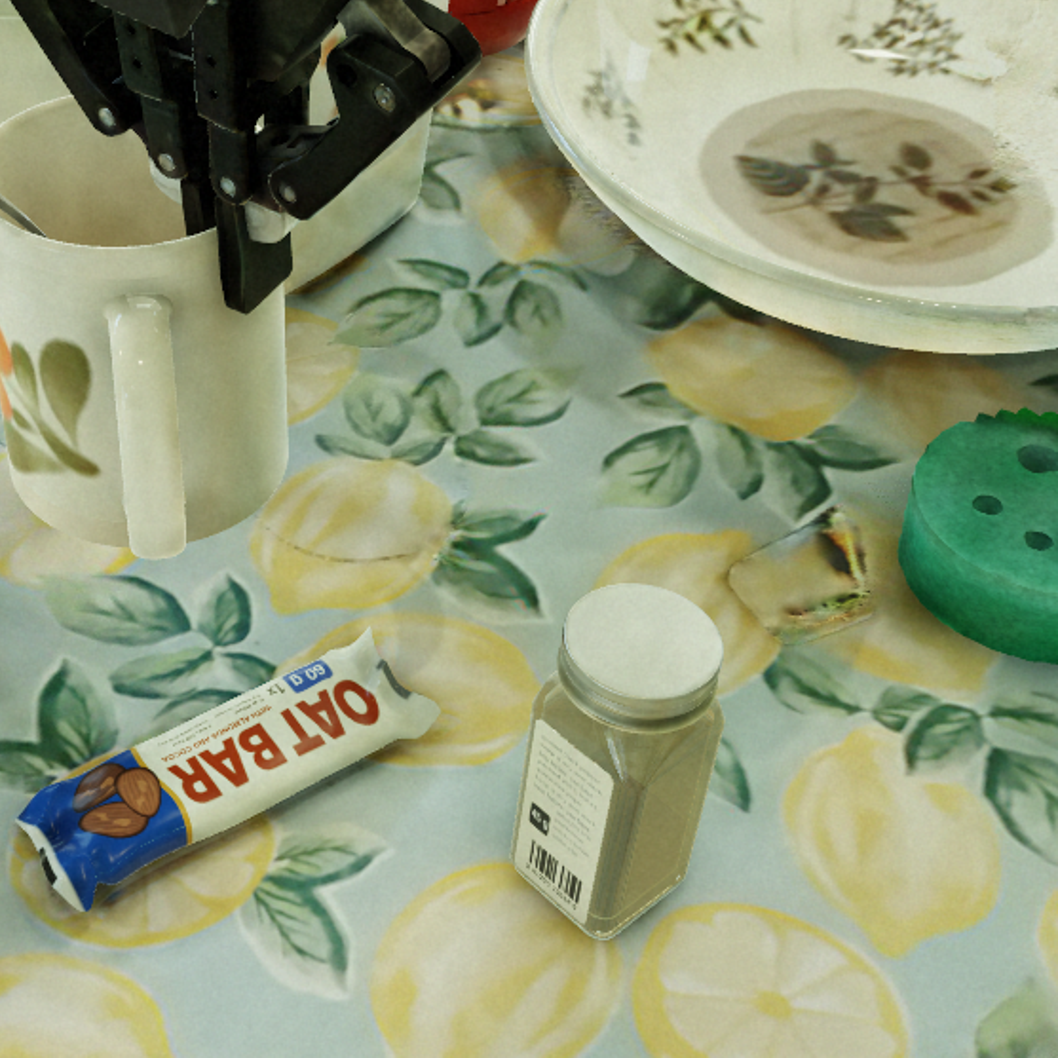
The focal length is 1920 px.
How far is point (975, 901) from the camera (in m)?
0.586
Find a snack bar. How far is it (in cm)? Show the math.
Position in the image: (183, 762)
Endpoints: (41, 862), (394, 676)
Size in pixels = sqrt((394 - 41)^2 + (862 - 676)^2) = 399 px
Actual size ≈ 12.9 cm
Distance from the camera = focal length * actual size / size in pixels = 1920 * 12.9 / 399 = 62.1 cm
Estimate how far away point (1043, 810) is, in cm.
61.2
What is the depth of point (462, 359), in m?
0.769
